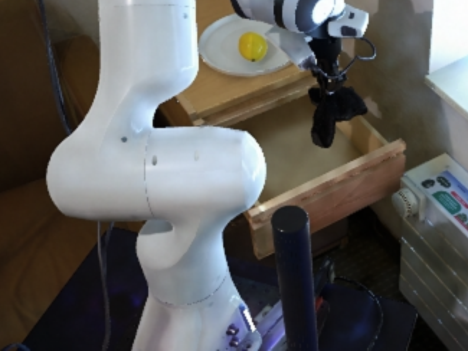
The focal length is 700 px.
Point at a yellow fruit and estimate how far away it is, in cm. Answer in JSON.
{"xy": [257, 45], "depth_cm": 164.6}
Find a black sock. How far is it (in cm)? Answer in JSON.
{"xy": [324, 111], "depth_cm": 151.2}
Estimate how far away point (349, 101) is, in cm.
150.8
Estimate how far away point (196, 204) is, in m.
0.797
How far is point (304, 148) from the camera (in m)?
1.743
